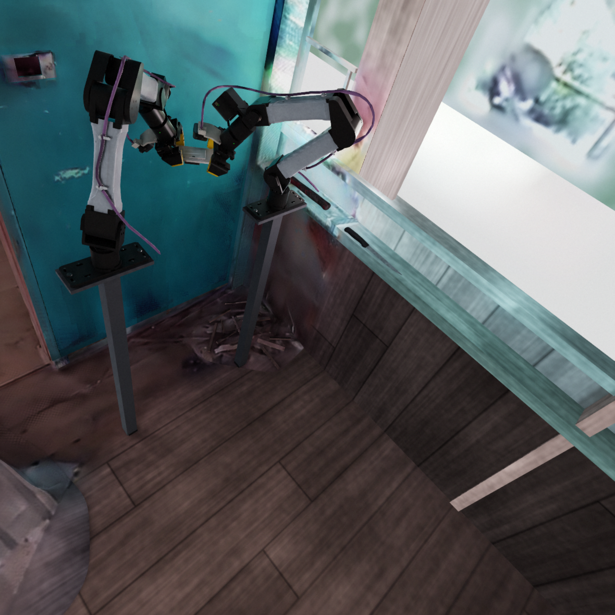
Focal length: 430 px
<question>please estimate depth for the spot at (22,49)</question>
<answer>Around 99.4 centimeters.</answer>
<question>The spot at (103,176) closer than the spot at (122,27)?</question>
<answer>yes</answer>
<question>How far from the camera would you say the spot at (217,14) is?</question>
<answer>Estimated at 127.7 centimeters.</answer>
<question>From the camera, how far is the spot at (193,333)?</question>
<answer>The camera is 211.7 centimeters from the spot at (193,333).</answer>
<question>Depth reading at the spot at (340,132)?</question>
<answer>111.3 centimeters.</answer>
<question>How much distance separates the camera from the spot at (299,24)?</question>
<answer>The camera is 146.5 centimeters from the spot at (299,24).</answer>
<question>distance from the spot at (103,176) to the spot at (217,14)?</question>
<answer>Roughly 71.0 centimeters in a straight line.</answer>
